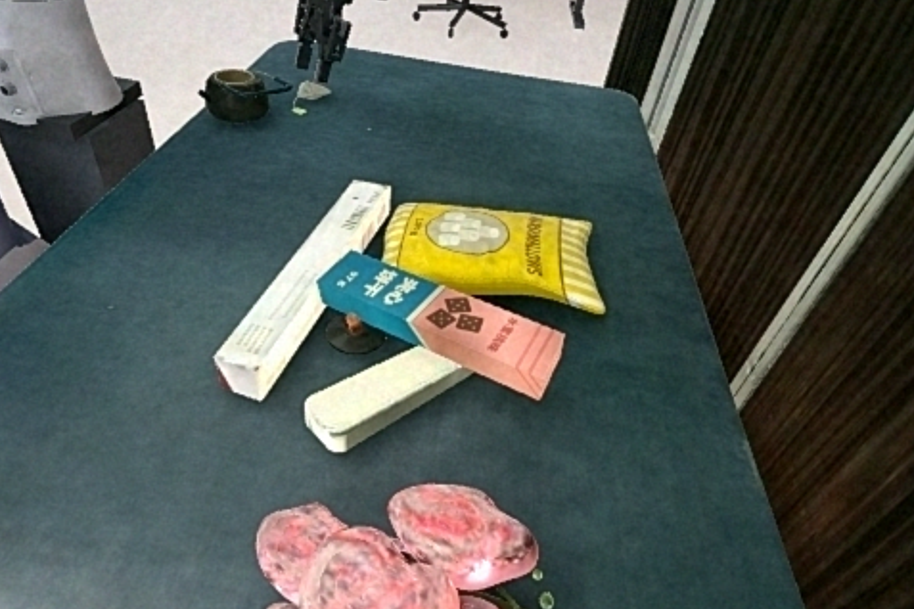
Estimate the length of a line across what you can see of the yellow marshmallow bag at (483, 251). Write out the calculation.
Actual span ≈ 22.9 cm
Endpoints: (385, 237), (589, 267)
Span in pixels = sqrt((589 - 385)^2 + (267 - 237)^2) = 206 px
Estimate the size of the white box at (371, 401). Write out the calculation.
Actual span ≈ 13.5 cm
Endpoints: (312, 431), (451, 361)
Span in pixels = sqrt((451 - 312)^2 + (431 - 361)^2) = 156 px
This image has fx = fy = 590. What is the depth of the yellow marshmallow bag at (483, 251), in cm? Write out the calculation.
Distance = focal length * actual span / span in pixels = 590 * 22.9 / 206 = 65.6 cm
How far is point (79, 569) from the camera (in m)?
0.380
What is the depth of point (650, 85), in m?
1.222
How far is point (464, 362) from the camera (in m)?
0.517
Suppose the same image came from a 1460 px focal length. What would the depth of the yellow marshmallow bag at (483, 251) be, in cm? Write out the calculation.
Distance = focal length * actual span / span in pixels = 1460 * 22.9 / 206 = 162.3 cm
